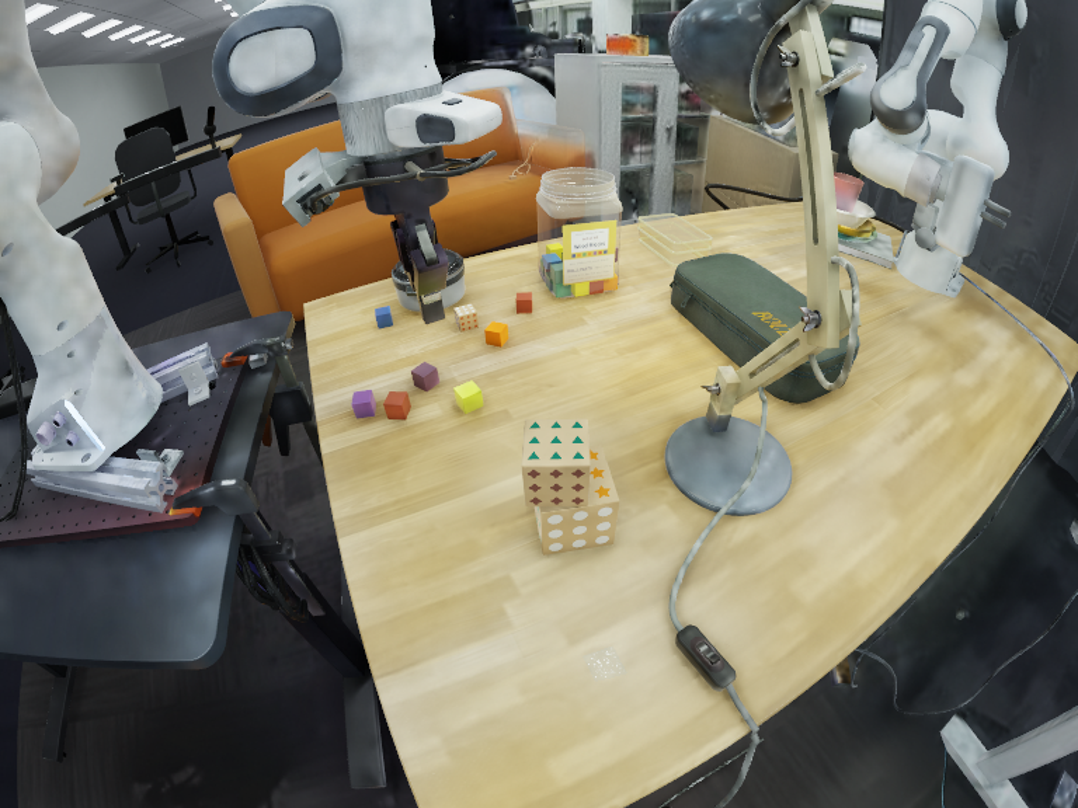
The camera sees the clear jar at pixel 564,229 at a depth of 74.1 centimeters.
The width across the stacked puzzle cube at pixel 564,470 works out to 5.3 centimeters.
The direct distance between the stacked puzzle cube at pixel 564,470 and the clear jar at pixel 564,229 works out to 47.3 centimeters.
